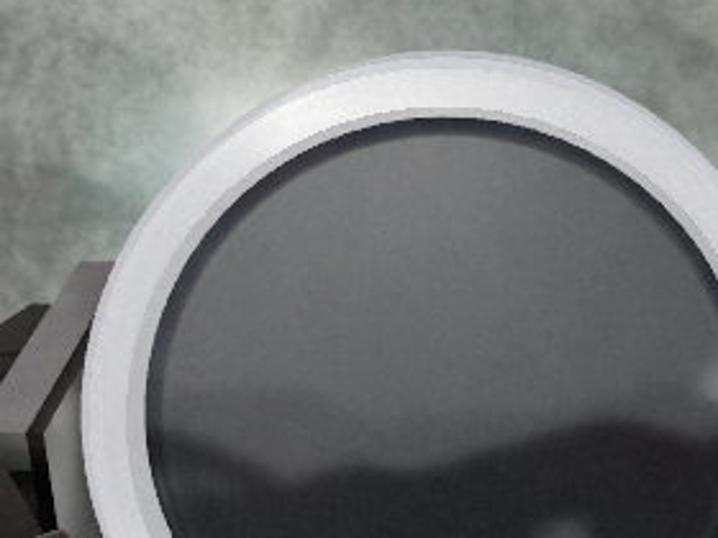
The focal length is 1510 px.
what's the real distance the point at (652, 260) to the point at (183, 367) 4.6 centimeters.
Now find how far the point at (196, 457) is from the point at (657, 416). 4.5 centimeters.
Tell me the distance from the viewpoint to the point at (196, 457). 14.8 centimeters.
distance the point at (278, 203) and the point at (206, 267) 0.9 centimeters.
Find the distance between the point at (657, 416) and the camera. 14.3 centimeters.
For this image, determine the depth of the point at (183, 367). 14.7 centimeters.
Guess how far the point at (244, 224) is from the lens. 14.5 centimeters.
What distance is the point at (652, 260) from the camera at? 14.1 centimeters.
